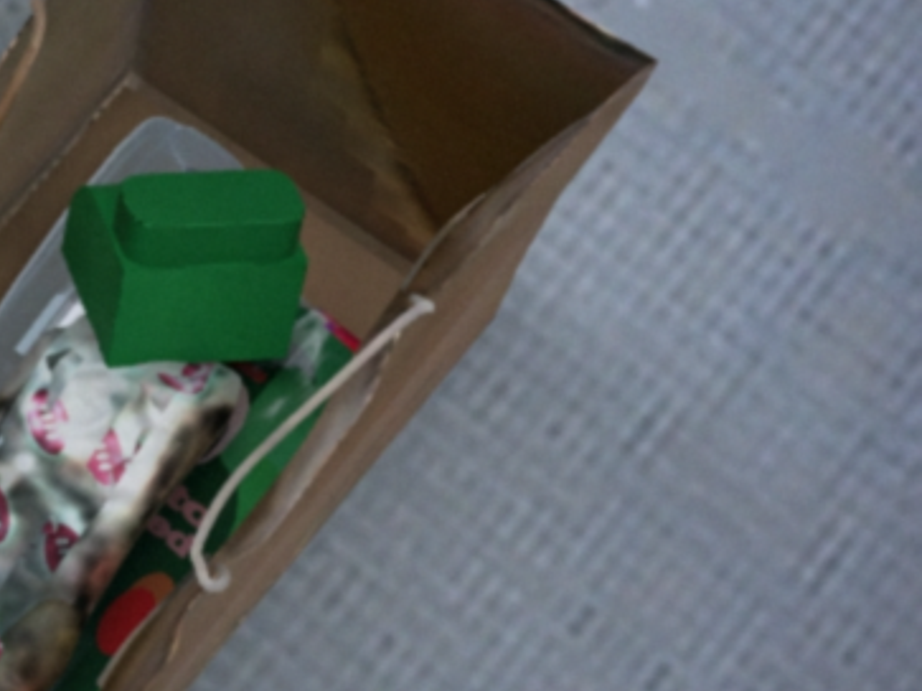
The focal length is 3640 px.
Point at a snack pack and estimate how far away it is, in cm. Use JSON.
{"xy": [64, 428], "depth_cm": 117.5}
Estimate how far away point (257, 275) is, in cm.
116.4
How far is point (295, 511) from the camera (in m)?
1.117
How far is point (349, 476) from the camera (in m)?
1.224
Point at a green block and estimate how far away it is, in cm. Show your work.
Location: (153, 278)
Edge pixels: (180, 173), (191, 362)
Size in pixels = √((191 − 180)² + (362 − 173)²) = 189 px
True size ≈ 6.3 cm
Depth = focal length × true size / size in pixels = 3640 × 6.3 / 189 = 121.3 cm
